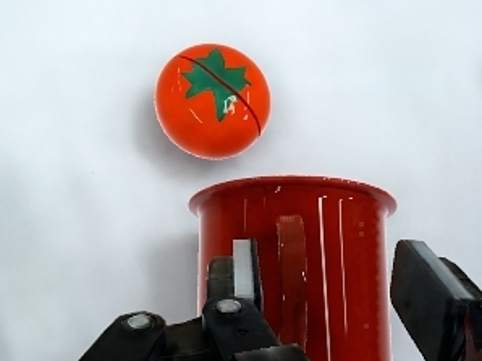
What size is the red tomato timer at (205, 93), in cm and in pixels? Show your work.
True size: about 5.7 cm
Edge pixels: (171, 59), (253, 142)
Size in pixels = sqrt((253 - 171)^2 + (142 - 59)^2) = 117 px
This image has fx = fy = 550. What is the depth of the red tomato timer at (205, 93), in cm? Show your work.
Depth = focal length * true size / size in pixels = 550 * 5.7 / 117 = 26.8 cm
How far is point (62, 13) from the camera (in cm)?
31.8
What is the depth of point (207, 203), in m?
0.231
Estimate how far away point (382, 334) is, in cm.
21.0
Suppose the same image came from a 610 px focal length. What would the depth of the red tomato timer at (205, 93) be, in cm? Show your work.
Depth = focal length * true size / size in pixels = 610 * 5.7 / 117 = 29.7 cm
